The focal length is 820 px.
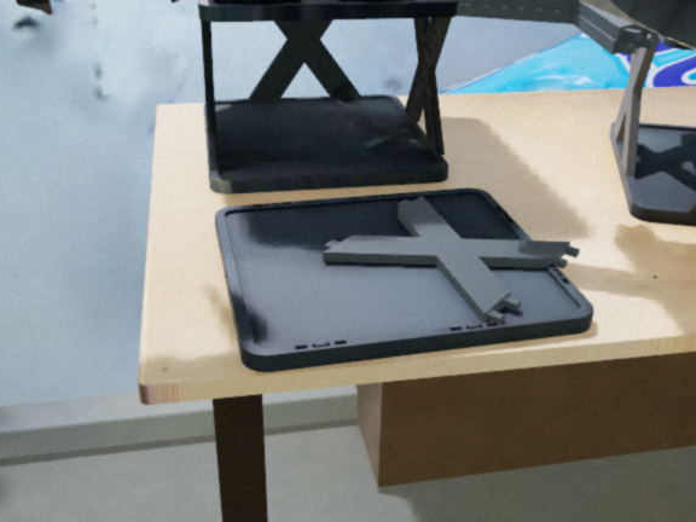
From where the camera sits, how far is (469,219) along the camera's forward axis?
753mm

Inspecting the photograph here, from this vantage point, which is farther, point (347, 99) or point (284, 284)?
point (347, 99)

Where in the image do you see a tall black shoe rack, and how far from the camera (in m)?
(250, 133), 0.946 m

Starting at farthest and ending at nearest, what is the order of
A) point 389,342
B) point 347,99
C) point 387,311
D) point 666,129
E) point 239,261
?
1. point 347,99
2. point 666,129
3. point 239,261
4. point 387,311
5. point 389,342

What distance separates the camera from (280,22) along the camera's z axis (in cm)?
100.9

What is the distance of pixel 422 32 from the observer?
92.1cm

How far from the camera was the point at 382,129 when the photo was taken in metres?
0.965

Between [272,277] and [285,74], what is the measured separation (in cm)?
46.1

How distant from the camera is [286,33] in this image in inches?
40.04

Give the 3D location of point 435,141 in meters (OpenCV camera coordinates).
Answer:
(0.094, -0.128, 0.876)

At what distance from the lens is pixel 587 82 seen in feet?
4.126

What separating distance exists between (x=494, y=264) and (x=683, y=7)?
49.3 centimetres

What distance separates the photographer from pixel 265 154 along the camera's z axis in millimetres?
890

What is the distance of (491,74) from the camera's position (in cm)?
138.2

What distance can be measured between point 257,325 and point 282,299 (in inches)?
1.58

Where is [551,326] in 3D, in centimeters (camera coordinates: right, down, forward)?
(14.9, 4.8, 59.7)

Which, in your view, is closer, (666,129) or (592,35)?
(592,35)

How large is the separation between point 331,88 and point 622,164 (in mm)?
386

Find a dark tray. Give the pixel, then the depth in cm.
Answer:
[311, 328], 59.0 cm
